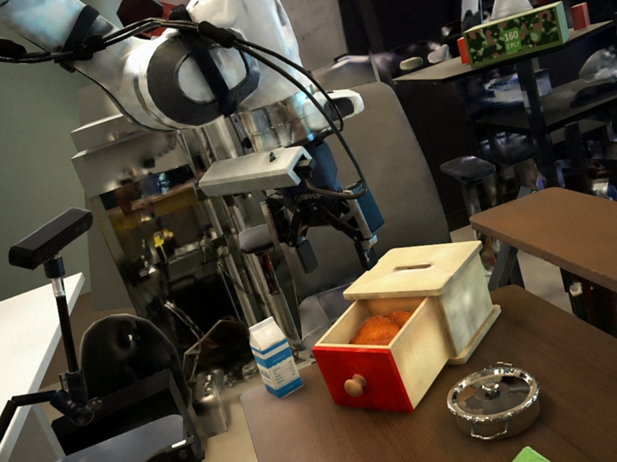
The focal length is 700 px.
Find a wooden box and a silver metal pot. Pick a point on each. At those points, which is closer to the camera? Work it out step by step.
Wooden box: pixel (439, 270), depth ≈ 91.3 cm
Silver metal pot: pixel (515, 423), depth ≈ 71.6 cm
Comparison: 71.6 < 91.3
Closer to the camera: silver metal pot
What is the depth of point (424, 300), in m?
0.866
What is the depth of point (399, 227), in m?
2.018
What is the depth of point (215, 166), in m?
0.755
